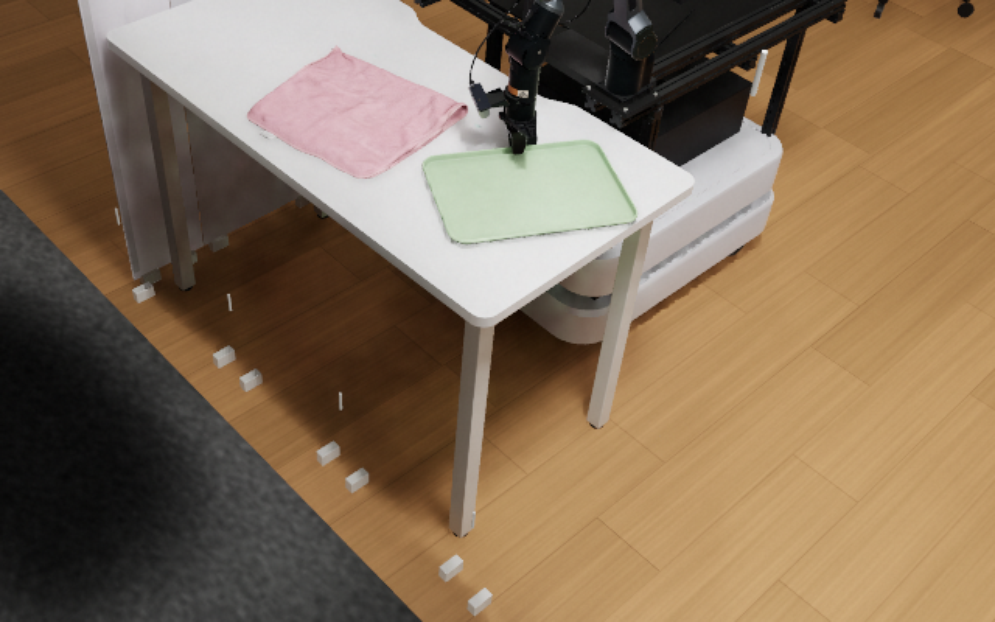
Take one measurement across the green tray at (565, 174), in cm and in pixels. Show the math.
True size ≈ 37.1 cm
Edges: (435, 201), (618, 178)
Apparent size = sqrt((618 - 435)^2 + (201 - 178)^2) = 184 px
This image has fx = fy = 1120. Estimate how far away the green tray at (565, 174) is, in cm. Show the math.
Depth = focal length * true size / apparent size = 1120 * 37.1 / 184 = 225.8 cm
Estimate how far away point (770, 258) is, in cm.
324.9
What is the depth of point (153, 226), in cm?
288.2
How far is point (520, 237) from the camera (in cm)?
206.5
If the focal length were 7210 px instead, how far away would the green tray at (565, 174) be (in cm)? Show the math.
Depth = focal length * true size / apparent size = 7210 * 37.1 / 184 = 1453.8 cm
